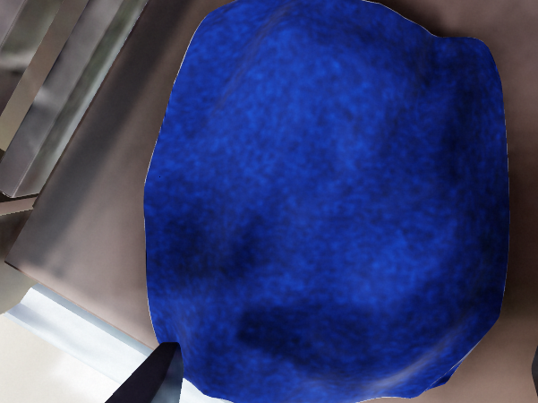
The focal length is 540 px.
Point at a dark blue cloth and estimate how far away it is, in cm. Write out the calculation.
Pixel: (266, 258)
Edge pixels: (143, 203), (509, 189)
Size in the image = sqrt((509 - 143)^2 + (203 - 189)^2) = 366 px
Physical size ≈ 9.7 cm
Depth = focal length * physical size / size in the image = 540 * 9.7 / 366 = 14.3 cm
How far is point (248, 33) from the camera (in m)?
0.14
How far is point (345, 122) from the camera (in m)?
0.13
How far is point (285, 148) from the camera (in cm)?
13.6
